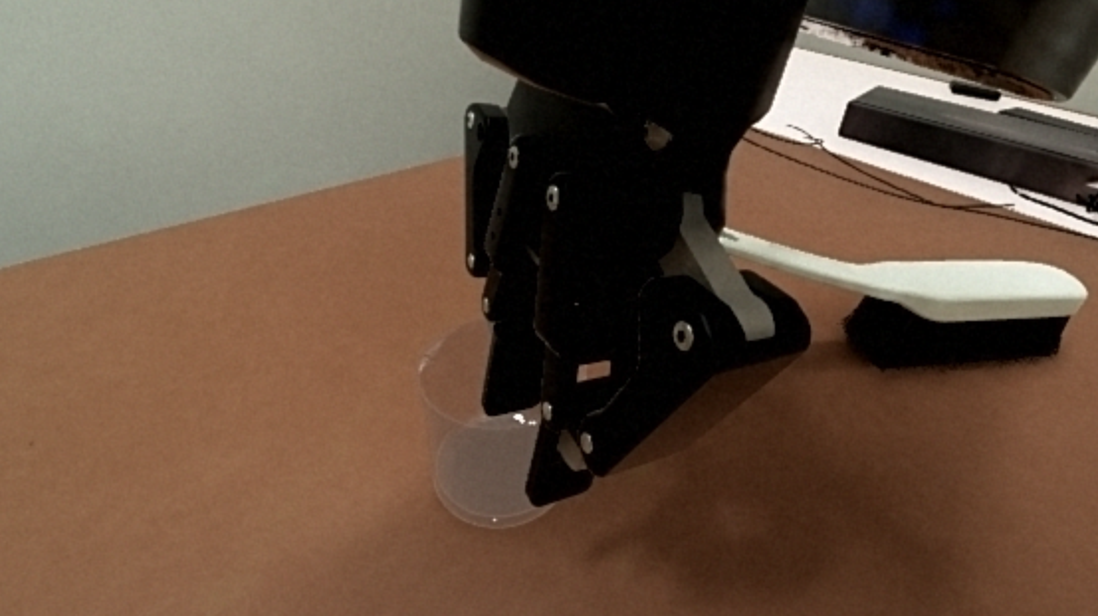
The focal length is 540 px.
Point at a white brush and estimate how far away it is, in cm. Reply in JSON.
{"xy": [932, 302], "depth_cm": 29.6}
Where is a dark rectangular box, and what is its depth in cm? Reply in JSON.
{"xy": [970, 137], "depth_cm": 64.5}
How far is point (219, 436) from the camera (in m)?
0.231
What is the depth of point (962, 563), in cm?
22.2
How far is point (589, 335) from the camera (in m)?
0.135
